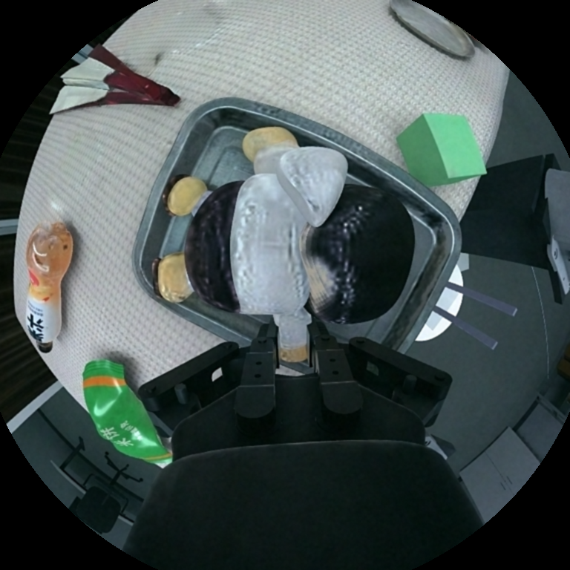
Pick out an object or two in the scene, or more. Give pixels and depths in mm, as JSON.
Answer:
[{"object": "green cube", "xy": [449, 156], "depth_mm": 98}, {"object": "plush doll", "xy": [241, 236], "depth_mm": 97}, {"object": "drink bottle", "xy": [44, 314], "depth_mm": 147}]

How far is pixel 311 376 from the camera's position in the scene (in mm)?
83

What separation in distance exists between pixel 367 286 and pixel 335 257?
0.82 inches

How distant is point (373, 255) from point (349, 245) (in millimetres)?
12

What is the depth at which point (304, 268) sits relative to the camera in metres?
0.104

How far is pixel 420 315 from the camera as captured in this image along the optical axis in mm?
155

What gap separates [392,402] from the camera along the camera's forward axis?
61mm

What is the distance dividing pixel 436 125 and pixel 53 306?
43.1 cm

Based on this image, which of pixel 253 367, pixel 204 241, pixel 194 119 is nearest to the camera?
pixel 253 367

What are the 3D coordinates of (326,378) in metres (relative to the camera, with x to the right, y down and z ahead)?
(0.015, 0.033, 0.071)

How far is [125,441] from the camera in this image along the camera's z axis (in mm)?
178

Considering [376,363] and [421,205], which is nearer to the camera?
[376,363]

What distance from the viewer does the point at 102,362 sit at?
0.176 metres

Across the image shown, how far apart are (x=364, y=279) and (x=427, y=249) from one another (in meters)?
0.115

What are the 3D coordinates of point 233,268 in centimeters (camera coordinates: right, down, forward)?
(-2.5, -0.8, 10.2)

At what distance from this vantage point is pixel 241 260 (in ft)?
0.325

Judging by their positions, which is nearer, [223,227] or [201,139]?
[223,227]

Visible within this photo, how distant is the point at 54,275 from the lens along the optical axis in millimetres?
142
